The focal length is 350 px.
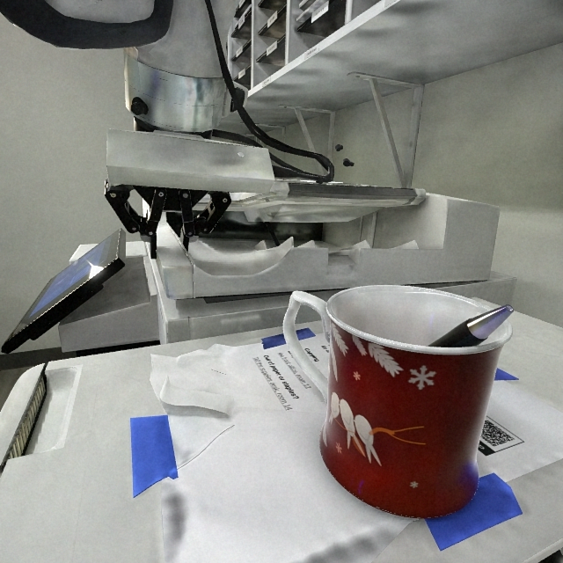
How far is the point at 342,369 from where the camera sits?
0.179 metres

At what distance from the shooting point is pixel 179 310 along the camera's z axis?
15.31 inches

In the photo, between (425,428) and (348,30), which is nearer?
(425,428)

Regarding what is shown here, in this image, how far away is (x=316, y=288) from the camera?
0.424 metres

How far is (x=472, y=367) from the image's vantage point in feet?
0.500

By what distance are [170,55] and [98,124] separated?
2076mm

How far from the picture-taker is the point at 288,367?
0.310m

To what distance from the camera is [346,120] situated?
3.653 ft

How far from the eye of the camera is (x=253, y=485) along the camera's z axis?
191mm

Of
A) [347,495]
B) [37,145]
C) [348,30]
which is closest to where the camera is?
[347,495]

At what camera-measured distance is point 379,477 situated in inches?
6.87

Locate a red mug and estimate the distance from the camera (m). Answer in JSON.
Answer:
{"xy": [423, 420], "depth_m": 0.159}

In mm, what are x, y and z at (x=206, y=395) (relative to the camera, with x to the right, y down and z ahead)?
(-56, 85, 262)

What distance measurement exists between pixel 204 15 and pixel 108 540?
1.085 feet

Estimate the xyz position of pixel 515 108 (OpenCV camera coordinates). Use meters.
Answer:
(0.423, -0.312, 0.632)

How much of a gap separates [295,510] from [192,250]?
1.476 ft

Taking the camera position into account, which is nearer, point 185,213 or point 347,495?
point 347,495

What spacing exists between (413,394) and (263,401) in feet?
0.439
